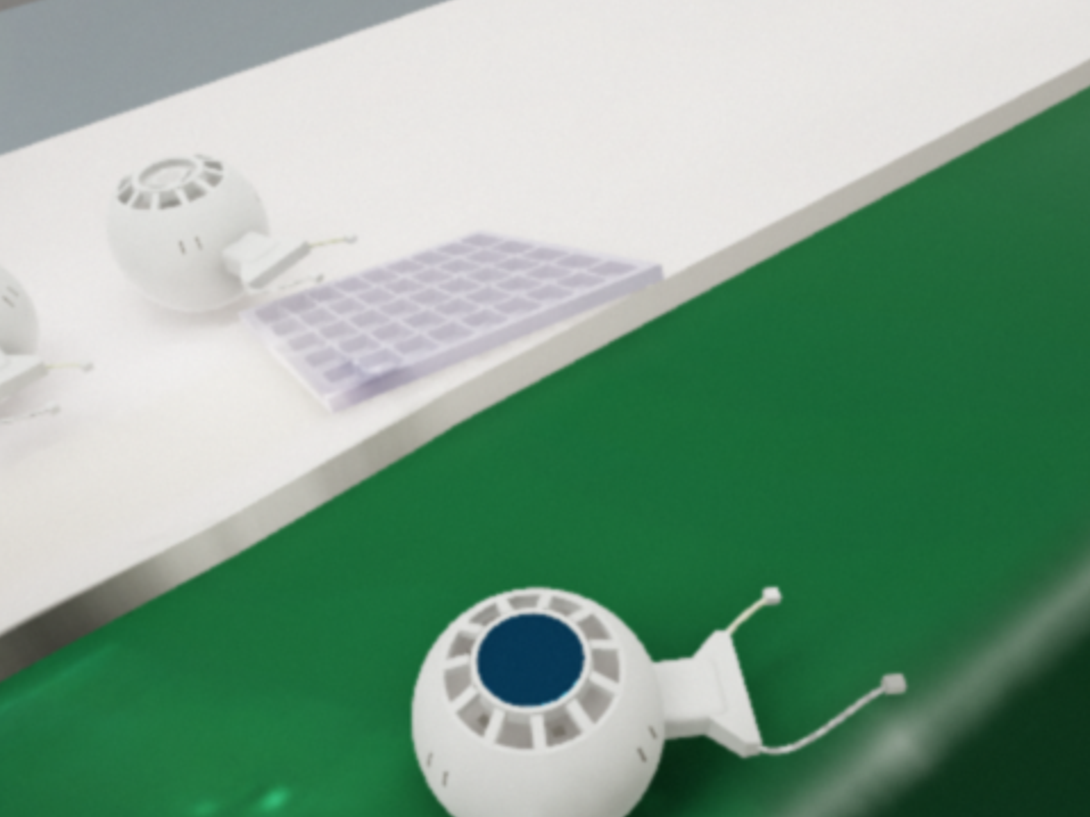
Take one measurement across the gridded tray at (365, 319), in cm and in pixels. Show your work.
Actual size ≈ 13.9 cm
Opposite edges: (282, 364), (605, 252)
Size in the image = √((605 − 282)² + (364 − 252)²) = 342 px
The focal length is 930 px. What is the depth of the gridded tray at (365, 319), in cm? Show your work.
Depth = focal length × actual size / size in the image = 930 × 13.9 / 342 = 37.8 cm
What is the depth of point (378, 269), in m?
0.395
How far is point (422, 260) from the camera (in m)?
0.401
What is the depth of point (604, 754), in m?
0.213
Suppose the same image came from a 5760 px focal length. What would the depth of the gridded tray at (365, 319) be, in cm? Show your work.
Depth = focal length × actual size / size in the image = 5760 × 13.9 / 342 = 234.1 cm
